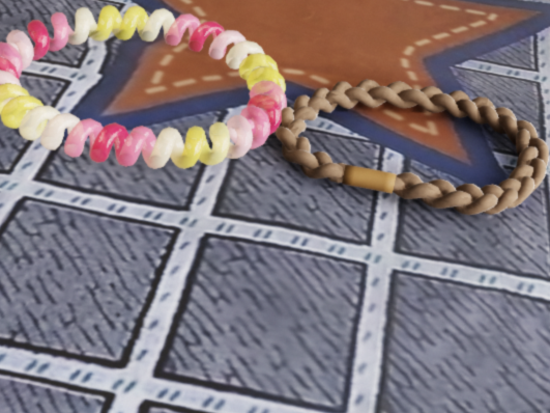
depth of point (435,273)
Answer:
Seen from the camera, point (435,273) lies at a depth of 17.9 centimetres.
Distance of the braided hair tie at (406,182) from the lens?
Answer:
The camera is separated from the braided hair tie at (406,182) by 19.3 centimetres.
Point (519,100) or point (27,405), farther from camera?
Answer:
For point (519,100) versus point (27,405), the deeper object is point (519,100).
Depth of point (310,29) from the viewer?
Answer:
The camera is separated from point (310,29) by 24.8 centimetres.
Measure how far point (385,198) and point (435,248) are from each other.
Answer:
The distance of point (385,198) from point (435,248) is about 1.8 centimetres.
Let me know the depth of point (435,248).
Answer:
Point (435,248) is at a depth of 18.5 centimetres.
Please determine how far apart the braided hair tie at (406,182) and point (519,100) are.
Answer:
A straight line from the braided hair tie at (406,182) to point (519,100) would be 5.7 centimetres long.
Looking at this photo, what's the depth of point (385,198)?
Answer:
Point (385,198) has a depth from the camera of 19.6 centimetres.
